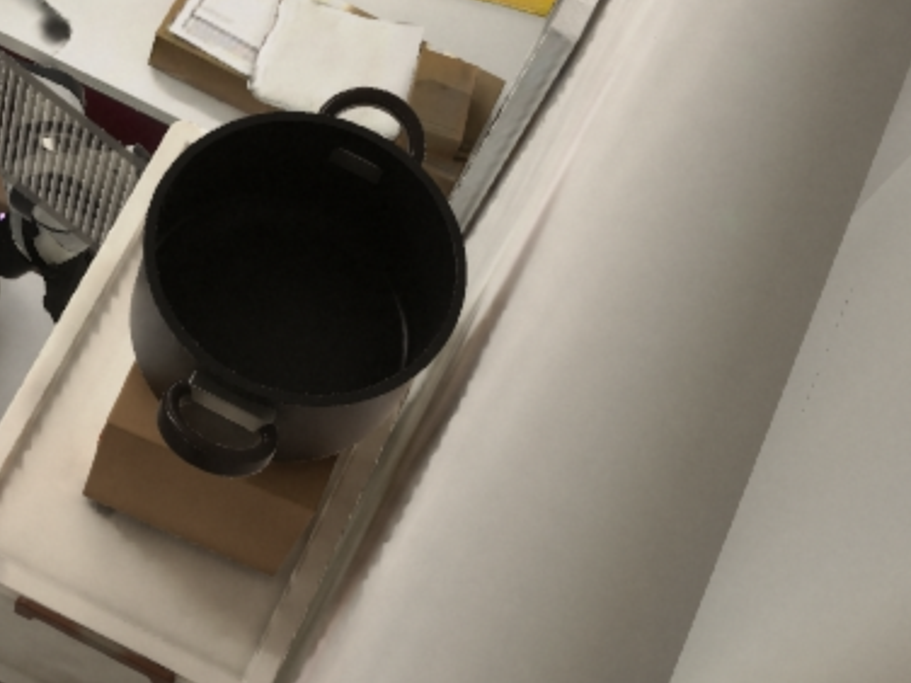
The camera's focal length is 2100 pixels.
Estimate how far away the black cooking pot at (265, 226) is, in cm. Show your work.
Real size ≈ 26.0 cm
Edge pixels: (250, 116), (339, 450)
Size in the image = √((339 − 250)² + (450 − 116)²) = 346 px
Depth = focal length × real size / size in the image = 2100 × 26.0 / 346 = 157.8 cm
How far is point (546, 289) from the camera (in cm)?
131.8
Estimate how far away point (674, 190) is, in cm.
95.5
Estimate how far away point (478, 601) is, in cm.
89.3
